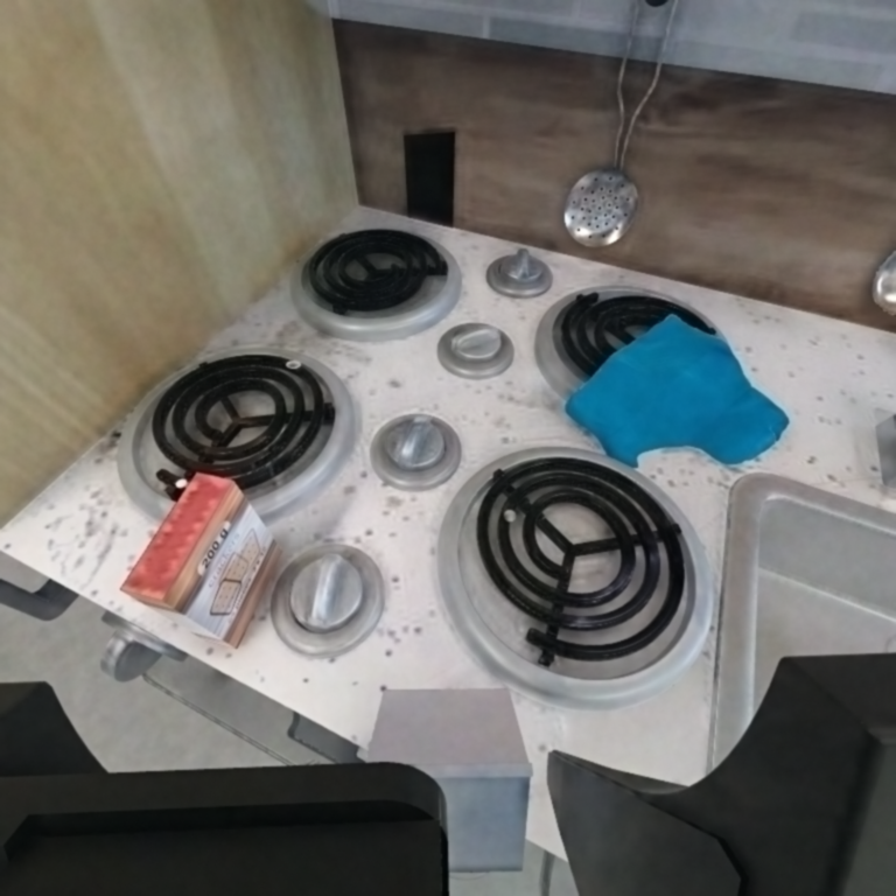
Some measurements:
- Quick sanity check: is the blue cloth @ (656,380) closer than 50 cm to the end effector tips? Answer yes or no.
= yes
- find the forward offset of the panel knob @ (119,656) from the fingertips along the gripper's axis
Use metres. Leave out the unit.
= 0.107
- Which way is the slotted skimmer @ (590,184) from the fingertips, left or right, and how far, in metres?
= 0.118 right
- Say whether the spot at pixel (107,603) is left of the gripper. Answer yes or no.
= yes
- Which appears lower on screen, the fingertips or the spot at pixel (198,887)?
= the spot at pixel (198,887)
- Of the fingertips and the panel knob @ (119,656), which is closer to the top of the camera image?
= the panel knob @ (119,656)
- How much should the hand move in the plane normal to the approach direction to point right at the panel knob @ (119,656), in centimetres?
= 16.7 left, 4.3 down
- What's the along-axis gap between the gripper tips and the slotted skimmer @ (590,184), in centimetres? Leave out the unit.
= 26.7
